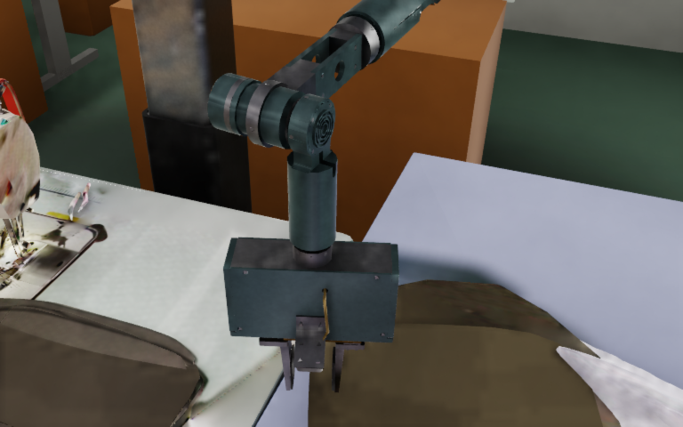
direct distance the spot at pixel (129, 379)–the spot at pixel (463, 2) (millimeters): 1635
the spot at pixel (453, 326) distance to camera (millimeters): 799
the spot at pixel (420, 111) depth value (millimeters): 1848
